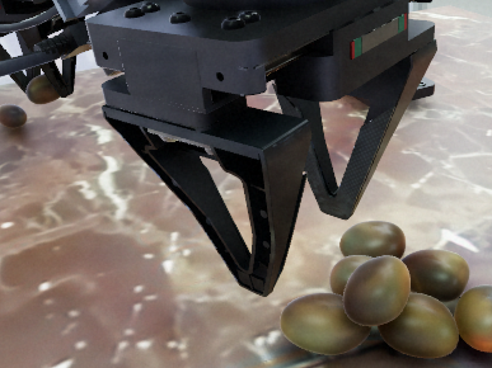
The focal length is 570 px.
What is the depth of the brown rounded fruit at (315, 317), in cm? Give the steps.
Actual size ≈ 3.6 cm
Edge pixels: (297, 298), (347, 351)
Apparent size = √((347 - 297)² + (351 - 298)²) = 73 px
Distance = focal length · actual size / apparent size = 570 · 3.6 / 73 = 28.1 cm
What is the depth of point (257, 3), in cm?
15.3
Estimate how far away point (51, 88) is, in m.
0.496
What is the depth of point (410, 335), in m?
0.266
